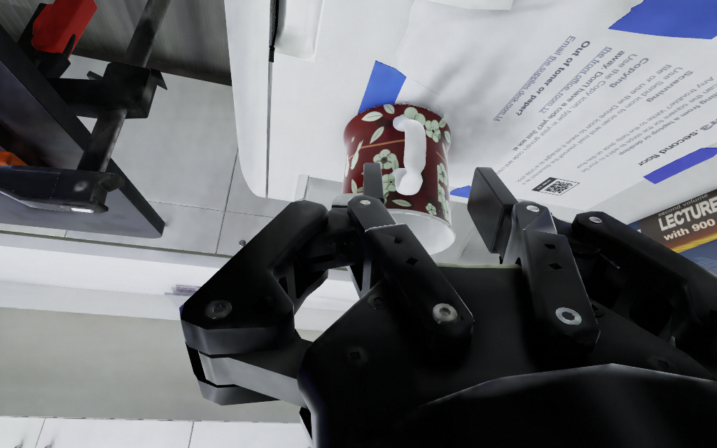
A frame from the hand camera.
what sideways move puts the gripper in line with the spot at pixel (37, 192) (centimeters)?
25.1 cm left

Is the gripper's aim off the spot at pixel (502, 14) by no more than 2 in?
no

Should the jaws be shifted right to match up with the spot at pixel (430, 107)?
yes

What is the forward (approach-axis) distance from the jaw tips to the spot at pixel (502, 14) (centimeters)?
about 8.6 cm

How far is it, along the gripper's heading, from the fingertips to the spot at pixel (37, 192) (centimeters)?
about 7.2 cm

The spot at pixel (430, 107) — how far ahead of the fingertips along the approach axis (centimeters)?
about 13.3 cm

